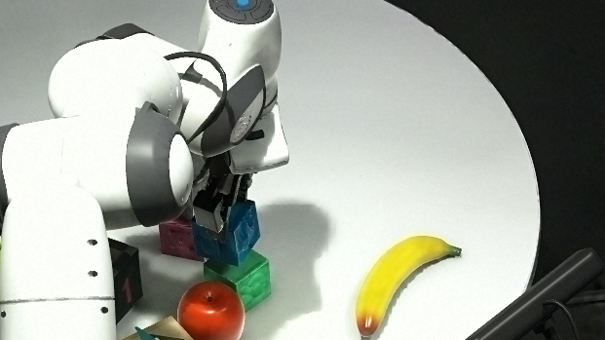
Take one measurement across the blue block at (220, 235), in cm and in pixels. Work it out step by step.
True size ≈ 7.6 cm
Opposite edges: (193, 241), (259, 229)
Apparent size = √((259 − 193)² + (241 − 229)²) = 67 px
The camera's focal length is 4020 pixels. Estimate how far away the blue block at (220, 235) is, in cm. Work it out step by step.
Distance = focal length × true size / apparent size = 4020 × 7.6 / 67 = 456.0 cm
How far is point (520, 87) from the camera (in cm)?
530.4
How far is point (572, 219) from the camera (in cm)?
547.1
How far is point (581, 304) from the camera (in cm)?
558.1
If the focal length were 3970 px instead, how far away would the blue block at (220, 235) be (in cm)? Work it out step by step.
Distance = focal length × true size / apparent size = 3970 × 7.6 / 67 = 450.3 cm
